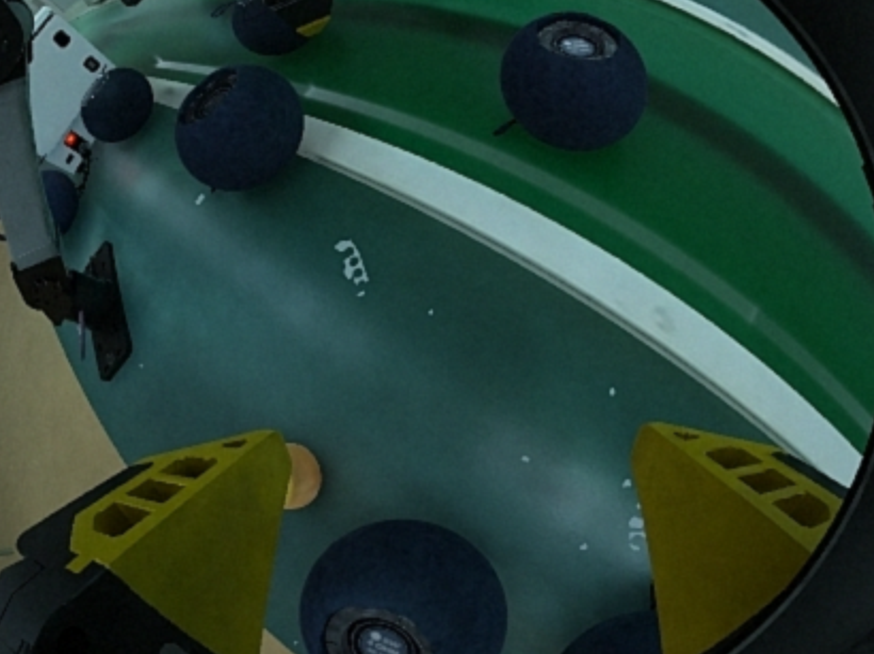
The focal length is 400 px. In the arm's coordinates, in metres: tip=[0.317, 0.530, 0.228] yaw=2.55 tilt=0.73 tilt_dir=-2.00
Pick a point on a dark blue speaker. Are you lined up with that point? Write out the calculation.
Dark blue speaker: pixel (572, 79)
Where the gripper would land if lowered vertically: (497, 428)
Gap right in the image ≈ 0.074 m
Gap up in the image ≈ 0.238 m
Image right, in the arm's axes = (cos(yaw), sin(yaw)) = (cos(2.55), sin(2.55)) = (-0.830, 0.558)
Image up, in the arm's axes = (-sin(yaw), cos(yaw)) = (-0.558, -0.830)
Move = gap right × image right + gap up × image up = 0.074 × (-0.830, 0.558) + 0.238 × (-0.558, -0.830) = (-0.194, -0.156) m
New position = tip + move = (0.317, 0.530) + (-0.194, -0.156) = (0.123, 0.374) m
Length of the move = √((-0.194)² + (-0.156)²) = 0.249 m
Lined up (within 0.02 m)? 0.249 ≥ 0.02, so no
